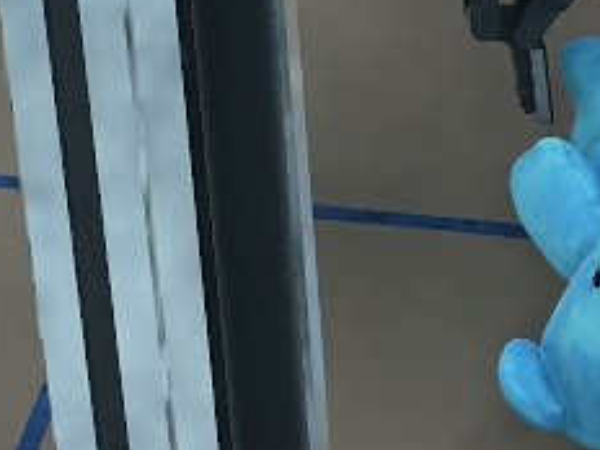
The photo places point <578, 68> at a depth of 1.82 m.
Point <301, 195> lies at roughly 0.96 m from the camera.
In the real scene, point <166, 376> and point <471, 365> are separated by 0.84 m, point to point.
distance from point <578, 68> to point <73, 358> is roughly 0.86 m
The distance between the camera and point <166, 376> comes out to 0.98 m.
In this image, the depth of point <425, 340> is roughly 1.82 m.
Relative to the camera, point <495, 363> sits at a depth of 1.81 m.
